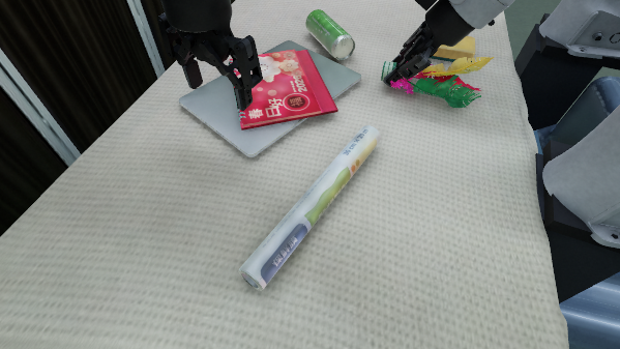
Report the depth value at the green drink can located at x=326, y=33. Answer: Maybe 70.7 centimeters.
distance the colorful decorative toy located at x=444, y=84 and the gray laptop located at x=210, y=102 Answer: About 44.3 centimeters apart.
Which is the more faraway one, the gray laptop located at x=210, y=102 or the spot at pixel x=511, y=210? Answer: I'd go with the gray laptop located at x=210, y=102.
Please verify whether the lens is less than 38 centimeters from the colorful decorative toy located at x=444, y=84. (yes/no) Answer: no
